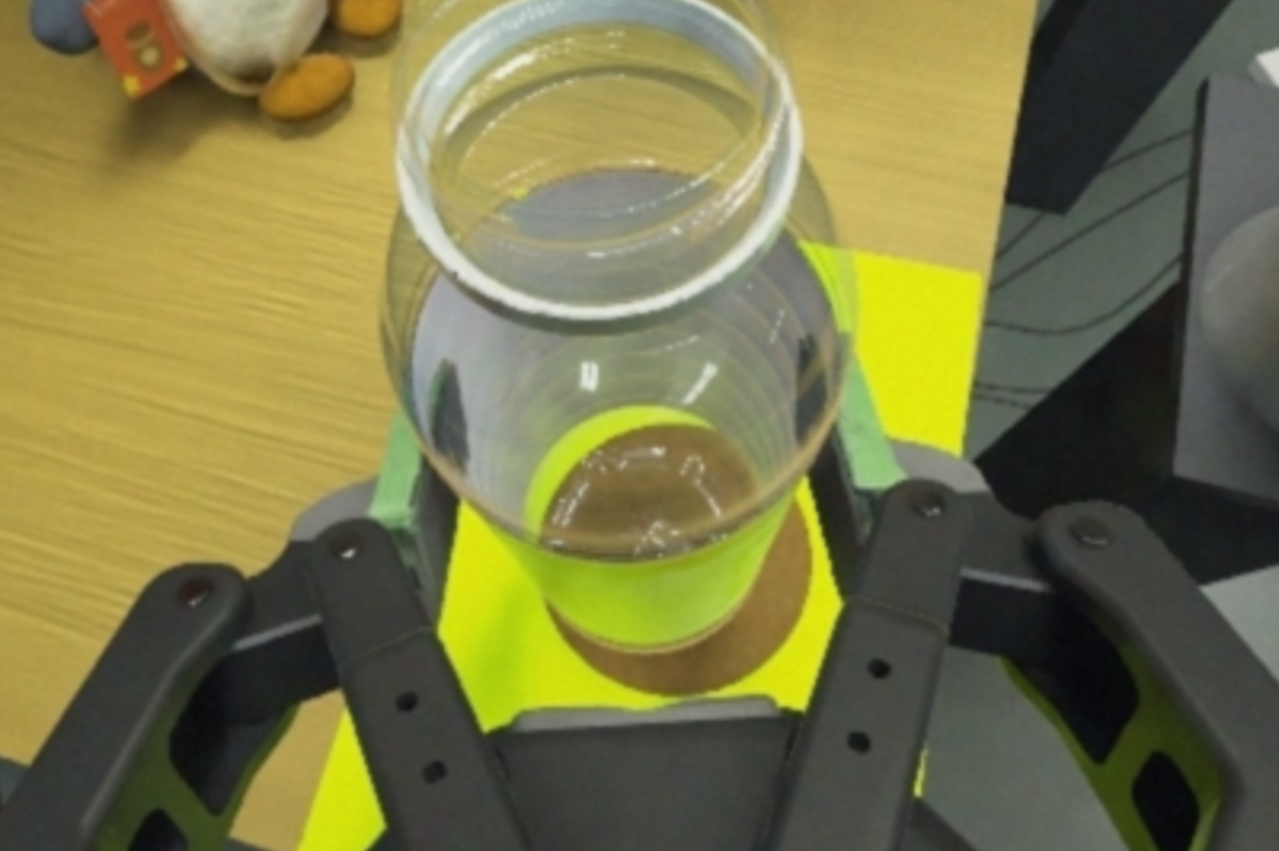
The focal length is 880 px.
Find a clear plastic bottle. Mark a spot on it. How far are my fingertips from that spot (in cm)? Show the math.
Where the fingertips would meet: at (627, 378), depth ≈ 16.3 cm
Clear plastic bottle: at (567, 388), depth ≈ 9.4 cm
Forward = object depth − fingertip depth = 9.4 − 16.3 = -6.9 cm
Right of the fingertips ≈ -0.7 cm
Down from the fingertips ≈ 0.4 cm
Distance = √(forward² + right² + down²) = √((-6.9)² + (-0.7)² + 0.4²) = 6.9 cm
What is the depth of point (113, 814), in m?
0.093
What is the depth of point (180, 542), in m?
0.421
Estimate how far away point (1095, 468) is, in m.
0.628
